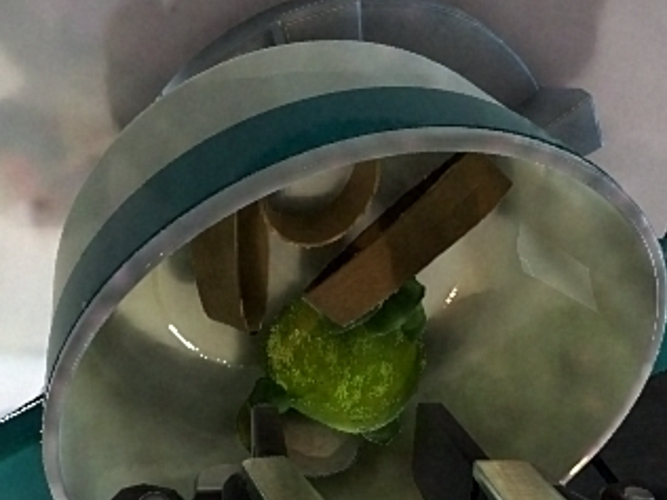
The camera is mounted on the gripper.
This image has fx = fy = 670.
**Question:** Looking at this photo, what's the depth of the brown band at [361, 283], in cm?
**Answer:** About 16 cm

**Question:** How much extra distance from the camera does the spot at [429, 376] have compared with the spot at [93, 136], in cm?
**Answer:** About 3 cm

**Question:** quick q: the spot at [3, 260] under 8.5 cm from the cam? Return a boolean.
**Answer:** False

**Question:** Determine whether the spot at [28, 1] or the spot at [606, 85] is closer to the camera.
**Answer:** The spot at [28, 1]

**Question:** How far away from the viewer does the spot at [429, 287] sit, in cm?
**Answer:** About 20 cm

**Question:** Check whether the distance from the camera to the spot at [651, 3] is below 9 cm. Return a boolean.
**Answer:** False

